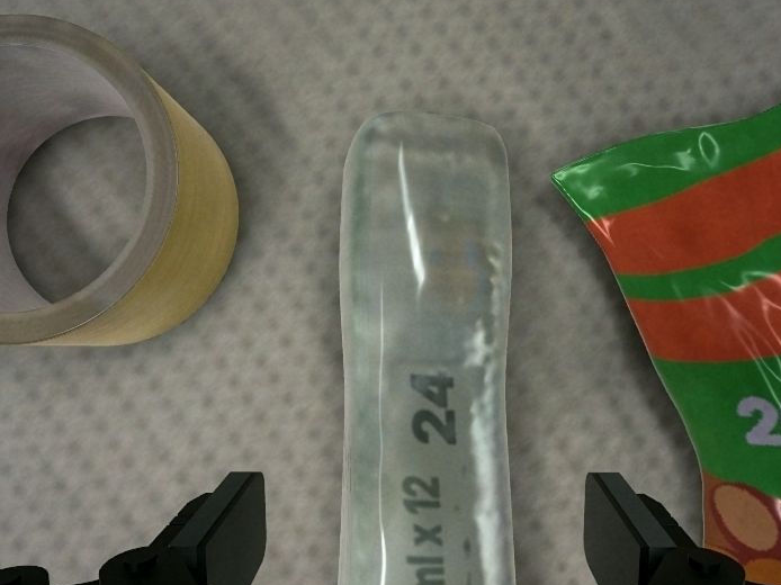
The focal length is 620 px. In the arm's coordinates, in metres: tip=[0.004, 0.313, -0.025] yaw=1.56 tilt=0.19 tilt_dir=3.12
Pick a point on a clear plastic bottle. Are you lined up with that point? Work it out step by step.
Clear plastic bottle: at (403, 484)
Where the gripper would land: (425, 496)
Gap right in the picture ≈ -0.006 m
Gap up in the picture ≈ 0.003 m
Picture right, in the arm's axes = (cos(yaw), sin(yaw)) = (cos(1.56), sin(1.56)) = (0.011, 1.000)
Picture up, in the arm's axes = (-sin(yaw), cos(yaw)) = (-1.000, 0.011)
Move = gap right × picture right + gap up × picture up = -0.006 × (0.011, 1.000) + 0.003 × (-1.000, 0.011) = (-0.003, -0.006) m
New position = tip + move = (0.004, 0.313) + (-0.003, -0.006) = (0.001, 0.307) m
Length of the move = √((-0.003)² + (-0.006)²) = 0.007 m
Lined up (within 0.02 m)? 0.007 < 0.02, so yes
